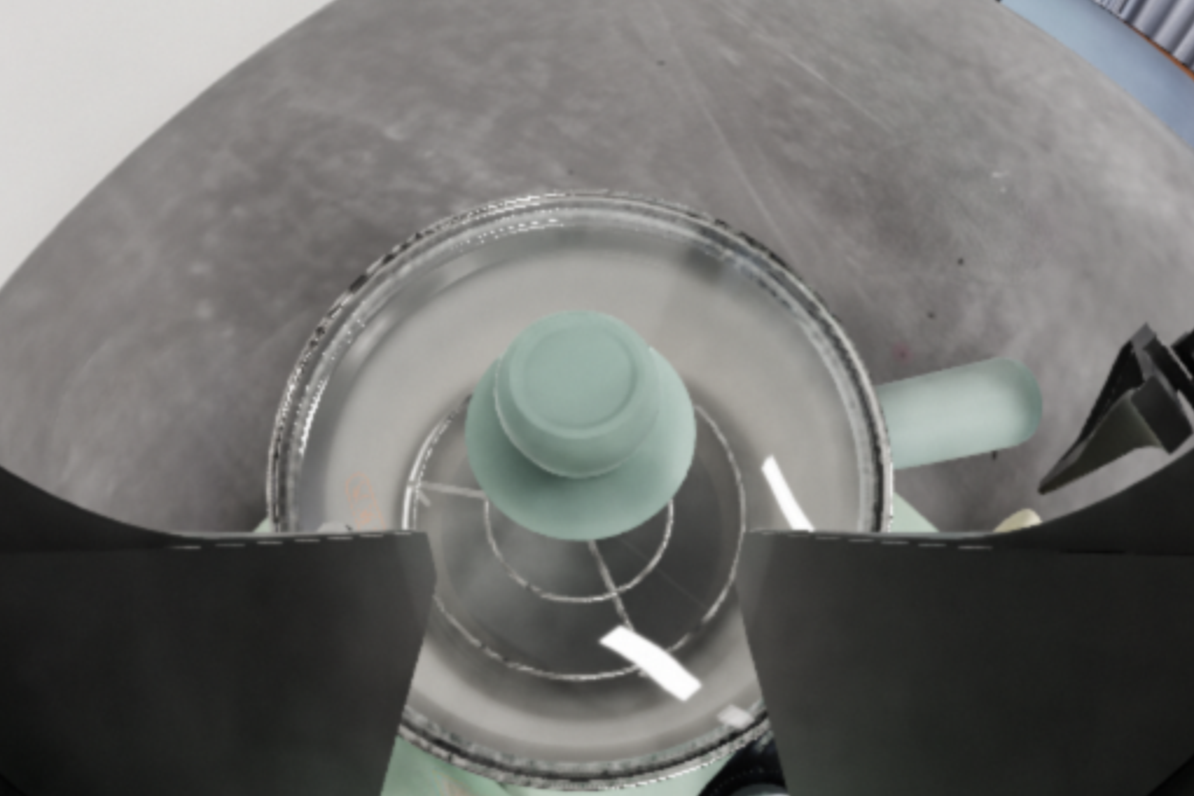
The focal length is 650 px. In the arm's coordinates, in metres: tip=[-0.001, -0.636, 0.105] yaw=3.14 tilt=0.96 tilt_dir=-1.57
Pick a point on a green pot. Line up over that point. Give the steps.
Green pot: at (954, 421)
Going straight down, the gripper lands at: (585, 573)
Error right in the image: about 0.114 m
Error up in the image: about 0.048 m
Image right, in the arm's axes = (cos(yaw), sin(yaw)) = (cos(3.14), sin(3.14)) = (-1.000, 0.002)
Image up, in the arm's axes = (-sin(yaw), cos(yaw)) = (-0.002, -1.000)
Move = error right * image right + error up * image up = 0.114 * (-1.000, 0.002) + 0.048 * (-0.002, -1.000) = (-0.114, -0.048) m
New position = tip + move = (-0.001, -0.636) + (-0.114, -0.048) = (-0.115, -0.684) m
Distance to move = sqrt((-0.114)^2 + (-0.048)^2) = 0.124 m
Lined up before moving (within 0.02 m)? 0.124 >= 0.02, so no
